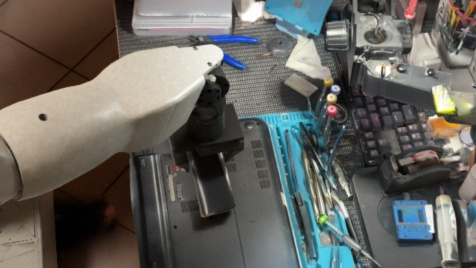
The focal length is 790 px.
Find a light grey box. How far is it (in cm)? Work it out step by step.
Pixel: (179, 16)
Edges: (132, 14), (232, 14)
Size in pixels = 232 − 132 = 100 px
Physical size ≈ 18.3 cm
Distance from the camera = focal length × physical size / size in pixels = 790 × 18.3 / 100 = 144.6 cm
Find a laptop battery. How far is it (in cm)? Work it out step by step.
Pixel: (157, 252)
Edges: (134, 223), (168, 219)
Size in pixels = √((168 − 134)² + (223 − 219)²) = 34 px
Physical size ≈ 5.3 cm
Distance from the camera = focal length × physical size / size in pixels = 790 × 5.3 / 34 = 123.1 cm
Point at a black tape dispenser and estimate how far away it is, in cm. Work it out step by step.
Pixel: (427, 166)
Edges: (378, 175), (440, 162)
Size in pixels = √((440 − 378)² + (175 − 162)²) = 63 px
Physical size ≈ 9.9 cm
Distance from the camera = focal length × physical size / size in pixels = 790 × 9.9 / 63 = 124.1 cm
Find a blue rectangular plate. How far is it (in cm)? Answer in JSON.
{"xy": [294, 0], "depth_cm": 144.3}
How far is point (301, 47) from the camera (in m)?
1.470
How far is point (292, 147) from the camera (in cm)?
133.8
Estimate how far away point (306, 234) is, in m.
1.252
